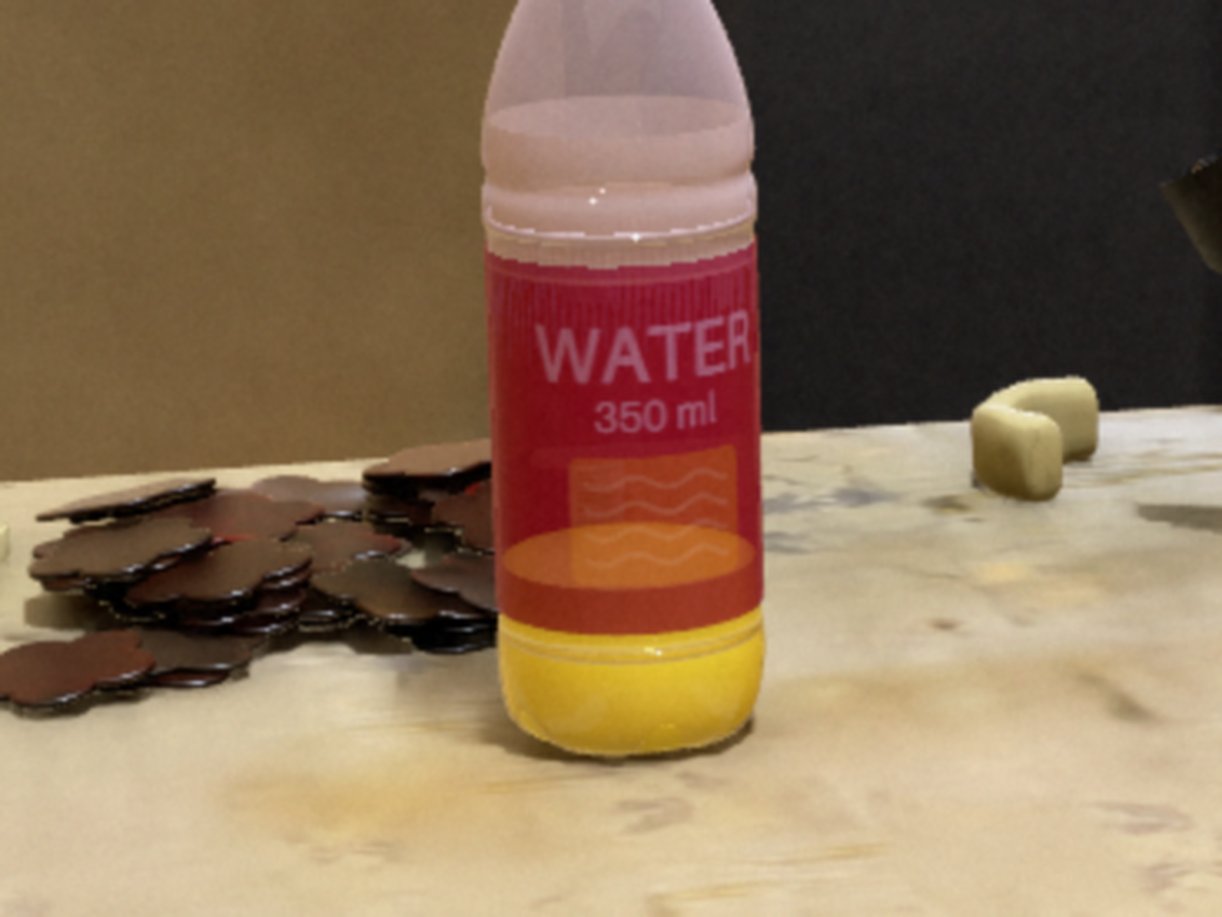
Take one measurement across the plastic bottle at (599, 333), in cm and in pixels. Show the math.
Physical span ≈ 5.3 cm
Edge pixels: (488, 336), (756, 330)
Span in pixels = √((756 - 488)² + (336 - 330)²) = 268 px
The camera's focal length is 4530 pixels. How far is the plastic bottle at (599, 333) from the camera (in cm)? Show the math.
Distance = focal length × physical span / span in pixels = 4530 × 5.3 / 268 = 89.6 cm
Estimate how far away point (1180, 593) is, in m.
1.017
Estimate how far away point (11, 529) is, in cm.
109.0
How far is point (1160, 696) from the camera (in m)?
0.941
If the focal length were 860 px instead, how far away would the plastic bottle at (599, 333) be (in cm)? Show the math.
Distance = focal length × physical span / span in pixels = 860 × 5.3 / 268 = 17.0 cm
